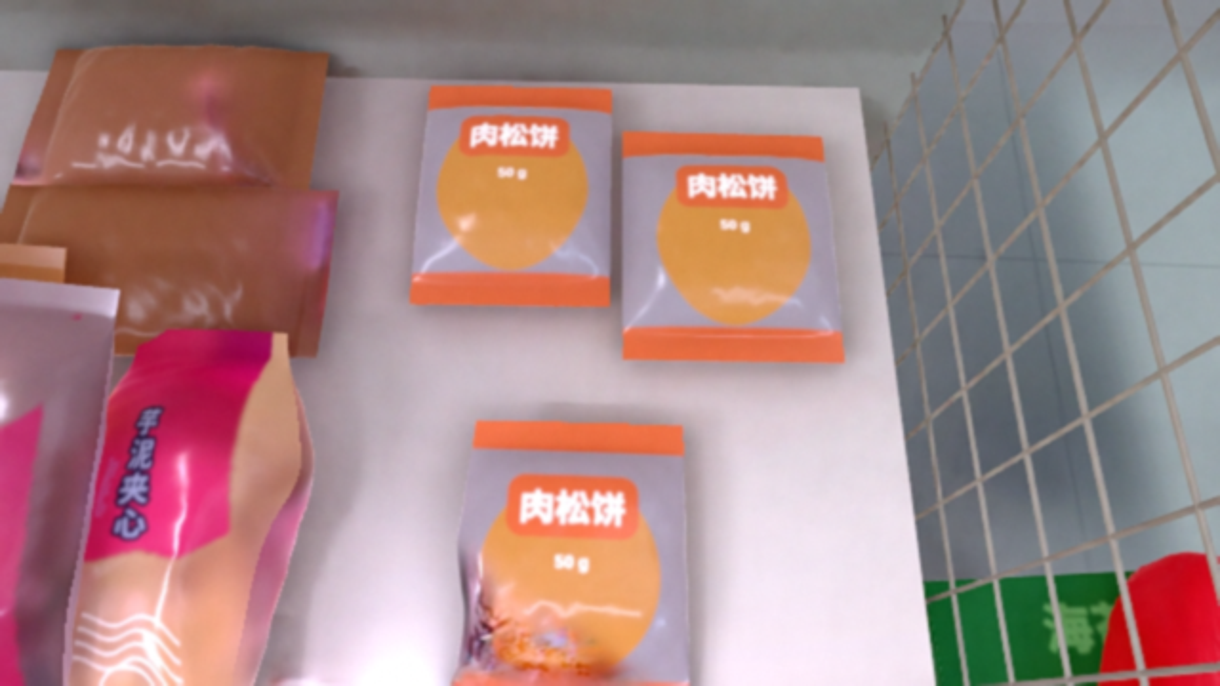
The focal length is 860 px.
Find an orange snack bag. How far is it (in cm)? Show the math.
Position in the image: (523, 241)
Endpoints: (419, 195), (609, 197)
Apparent size = √((609 − 419)² + (197 − 195)²) = 190 px
Physical size ≈ 10.7 cm
Depth = focal length × physical size ÷ apparent size = 860 × 10.7 ÷ 190 = 48.4 cm
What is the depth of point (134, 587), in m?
0.36
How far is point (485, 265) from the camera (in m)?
0.47
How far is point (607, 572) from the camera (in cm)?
39.6
